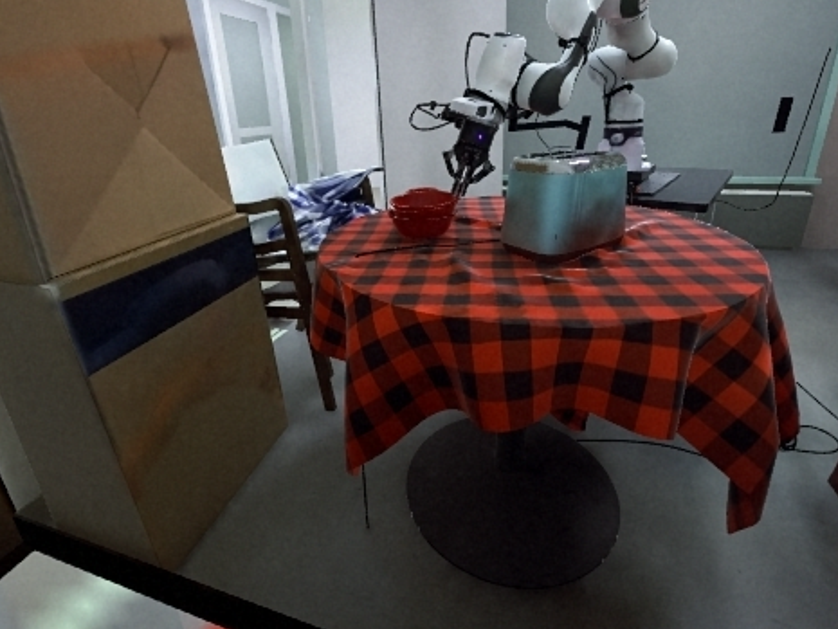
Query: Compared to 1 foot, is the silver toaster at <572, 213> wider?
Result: no
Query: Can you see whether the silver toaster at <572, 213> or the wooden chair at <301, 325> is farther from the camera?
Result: the wooden chair
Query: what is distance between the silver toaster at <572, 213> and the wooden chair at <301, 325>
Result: ~5.5 feet
